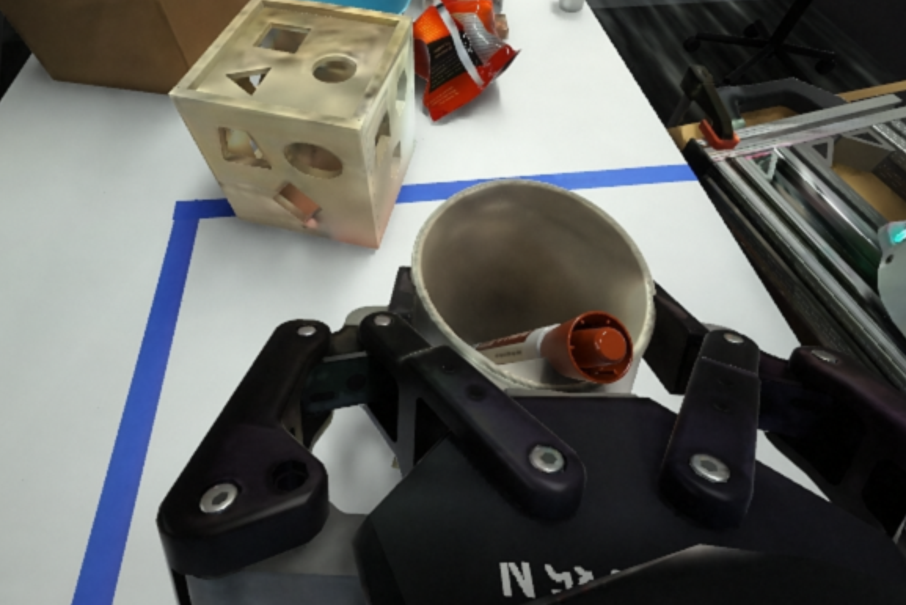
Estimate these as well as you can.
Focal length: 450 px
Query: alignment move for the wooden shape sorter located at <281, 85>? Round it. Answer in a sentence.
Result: Getting the TCP in line with the wooden shape sorter located at <281, 85> takes 15 cm to the left and 7 cm up.
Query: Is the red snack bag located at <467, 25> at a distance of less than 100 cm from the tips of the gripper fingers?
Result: yes
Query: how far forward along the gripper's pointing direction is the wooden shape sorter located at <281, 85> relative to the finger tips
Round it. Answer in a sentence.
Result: Projected onto the approach axis, the distance from the fingertips to the wooden shape sorter located at <281, 85> comes to 19 cm.
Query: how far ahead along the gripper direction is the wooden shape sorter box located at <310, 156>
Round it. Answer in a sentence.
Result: The axial distance from the jaws to the wooden shape sorter box located at <310, 156> is 31 cm.
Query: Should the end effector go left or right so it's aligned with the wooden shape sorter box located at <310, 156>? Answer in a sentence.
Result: Aligning the TCP with the wooden shape sorter box located at <310, 156> requires a shift to the left.
